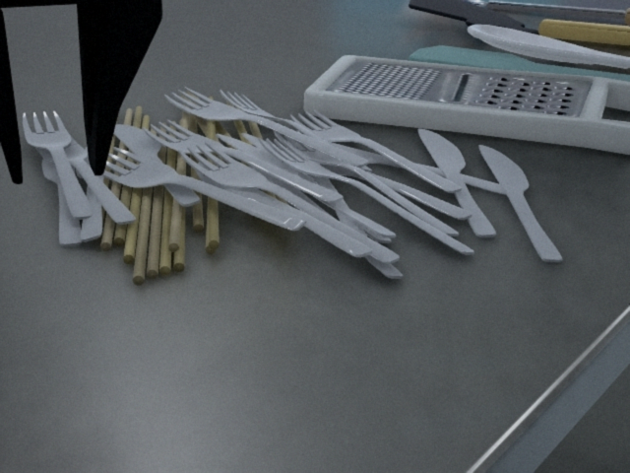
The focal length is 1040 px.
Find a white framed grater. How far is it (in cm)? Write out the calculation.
Position in the image: (408, 98)
Endpoints: (316, 79), (602, 114)
Span in the image = √((602 - 316)² + (114 - 79)²) = 288 px
Physical span ≈ 20.1 cm
Distance = focal length × physical span / span in the image = 1040 × 20.1 / 288 = 72.6 cm
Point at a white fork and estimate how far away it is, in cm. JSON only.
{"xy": [426, 175], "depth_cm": 61.0}
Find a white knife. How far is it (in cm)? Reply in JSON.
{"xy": [511, 172], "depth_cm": 62.4}
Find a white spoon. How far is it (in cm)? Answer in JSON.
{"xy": [499, 35], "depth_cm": 91.4}
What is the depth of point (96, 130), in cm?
39.1
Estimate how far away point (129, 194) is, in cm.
58.3
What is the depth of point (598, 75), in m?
0.80
